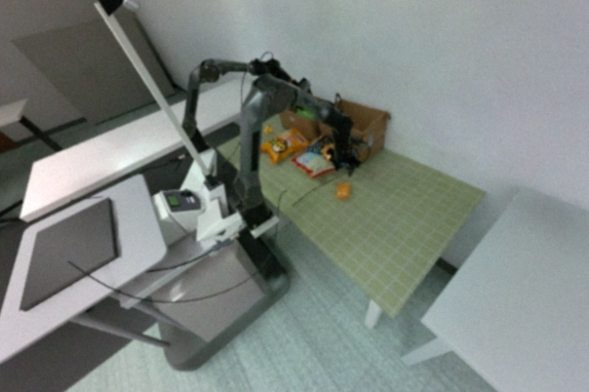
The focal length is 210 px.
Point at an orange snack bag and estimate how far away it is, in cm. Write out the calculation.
Location: (289, 146)
Endpoints: (267, 154), (302, 135)
Apparent size = sqrt((302 - 267)^2 + (154 - 135)^2) = 40 px
True size: about 21.0 cm
Distance from the camera = focal length * true size / apparent size = 210 * 21.0 / 40 = 110.2 cm
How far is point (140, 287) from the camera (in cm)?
70.6
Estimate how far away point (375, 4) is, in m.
0.743
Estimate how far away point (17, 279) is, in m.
0.633
